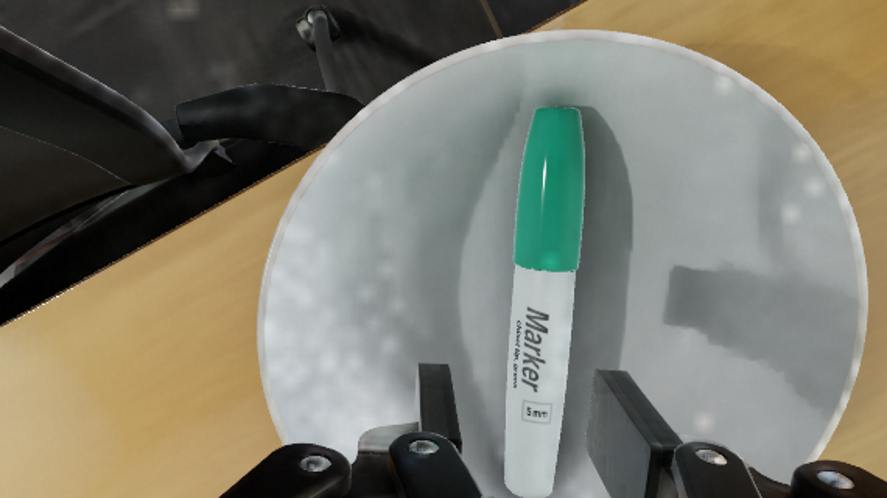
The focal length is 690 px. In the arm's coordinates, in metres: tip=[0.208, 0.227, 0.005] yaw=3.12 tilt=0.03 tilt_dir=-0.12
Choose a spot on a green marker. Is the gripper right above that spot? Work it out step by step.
Green marker: at (539, 380)
Where the gripper would land: (482, 290)
Offset right in the picture ≈ 0.018 m
Offset up in the picture ≈ -0.023 m
Picture right, in the arm's axes = (cos(yaw), sin(yaw)) = (cos(3.12), sin(3.12)) = (-1.000, 0.022)
Picture up, in the arm's axes = (-sin(yaw), cos(yaw)) = (-0.022, -1.000)
Move = offset right · picture right + offset up · picture up = 0.018 · (-1.000, 0.022) + (-0.023) · (-0.022, -1.000) = (-0.017, 0.023) m
New position = tip + move = (0.208, 0.227) + (-0.017, 0.023) = (0.191, 0.250) m
Distance to move = √((-0.017)² + 0.023²) = 0.029 m
Lined up (within 0.02 m)? 0.029 ≥ 0.02, so no
